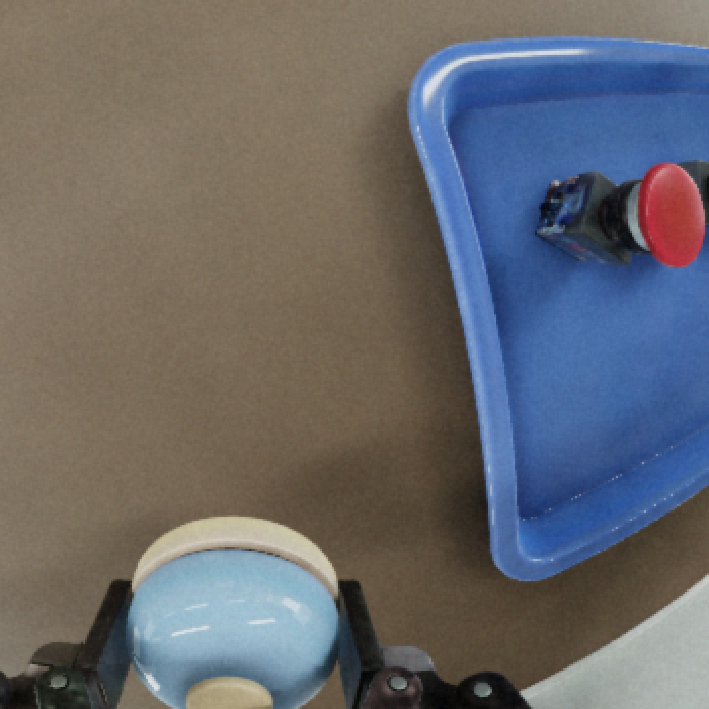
| the red button @ <643, 211> range from camera | 138 mm |
| the light blue bell @ <201, 592> observed depth | 94 mm |
| the spot at <649, 383> vs the spot at <69, 570> depth delta | 43 mm |
| the spot at <685, 572> minus the spot at <359, 531> depth | 76 mm |
| the spot at <438, 333> depth value | 214 mm |
